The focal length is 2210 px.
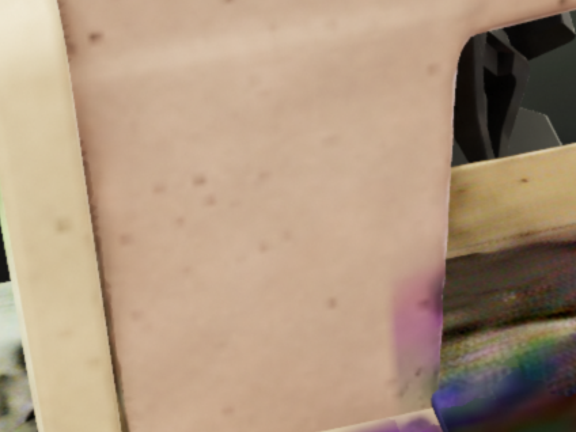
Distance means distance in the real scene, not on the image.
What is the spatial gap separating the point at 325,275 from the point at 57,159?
0.126 m

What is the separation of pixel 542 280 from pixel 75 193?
0.240 metres

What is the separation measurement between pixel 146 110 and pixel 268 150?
5.0 cm

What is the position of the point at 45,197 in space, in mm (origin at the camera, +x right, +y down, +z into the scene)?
(-86, -6, 785)

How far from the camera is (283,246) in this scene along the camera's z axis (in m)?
0.835

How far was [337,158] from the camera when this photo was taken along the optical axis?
0.821 meters

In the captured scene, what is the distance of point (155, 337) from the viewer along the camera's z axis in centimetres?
84.4

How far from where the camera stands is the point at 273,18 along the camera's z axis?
2.577ft

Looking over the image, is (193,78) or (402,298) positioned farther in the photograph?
(402,298)

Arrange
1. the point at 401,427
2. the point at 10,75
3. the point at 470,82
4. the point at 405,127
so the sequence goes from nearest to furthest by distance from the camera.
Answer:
the point at 10,75 < the point at 405,127 < the point at 401,427 < the point at 470,82

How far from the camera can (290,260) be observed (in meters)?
0.839

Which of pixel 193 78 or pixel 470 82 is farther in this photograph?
pixel 470 82

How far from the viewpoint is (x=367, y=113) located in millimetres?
814

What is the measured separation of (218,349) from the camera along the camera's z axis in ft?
2.799

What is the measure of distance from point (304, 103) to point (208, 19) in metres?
0.051

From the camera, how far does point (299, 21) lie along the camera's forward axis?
2.586 feet

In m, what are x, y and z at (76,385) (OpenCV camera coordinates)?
(-0.081, 0.065, 0.845)

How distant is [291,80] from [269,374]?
12.9 centimetres

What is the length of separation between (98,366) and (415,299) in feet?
0.412

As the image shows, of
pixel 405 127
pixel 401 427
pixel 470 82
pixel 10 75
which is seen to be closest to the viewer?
pixel 10 75

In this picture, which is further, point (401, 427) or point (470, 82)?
point (470, 82)

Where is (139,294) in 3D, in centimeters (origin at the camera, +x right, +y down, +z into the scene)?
(-5.6, 2.9, 83.2)

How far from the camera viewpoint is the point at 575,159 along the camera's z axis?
1.003m
